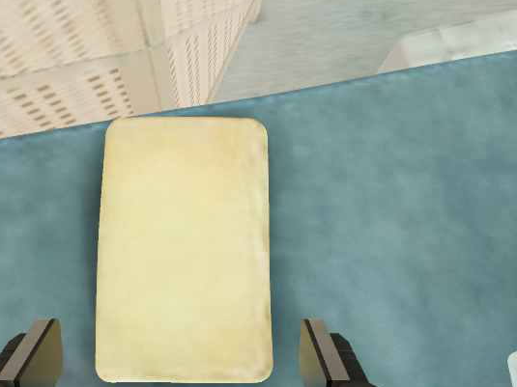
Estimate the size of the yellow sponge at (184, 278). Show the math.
Actual size ≈ 10.8 cm
Opposite edges: (184, 116), (184, 382)
Size in the image = 382 - 116 = 266 px
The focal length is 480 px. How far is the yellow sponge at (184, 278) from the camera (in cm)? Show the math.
Depth = focal length × actual size / size in the image = 480 × 10.8 / 266 = 19.5 cm
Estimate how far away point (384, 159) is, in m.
0.239
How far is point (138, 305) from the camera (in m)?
0.190
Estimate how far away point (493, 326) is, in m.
0.220
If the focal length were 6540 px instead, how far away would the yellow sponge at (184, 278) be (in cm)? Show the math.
Depth = focal length × actual size / size in the image = 6540 × 10.8 / 266 = 265.5 cm
